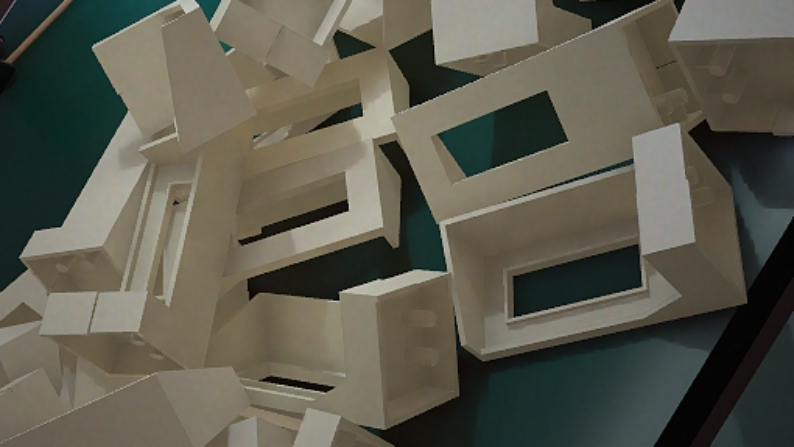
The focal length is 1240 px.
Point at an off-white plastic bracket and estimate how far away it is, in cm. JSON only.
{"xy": [706, 263], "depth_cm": 40.7}
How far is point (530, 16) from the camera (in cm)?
48.2
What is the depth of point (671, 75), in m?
0.47
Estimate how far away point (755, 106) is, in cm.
45.7
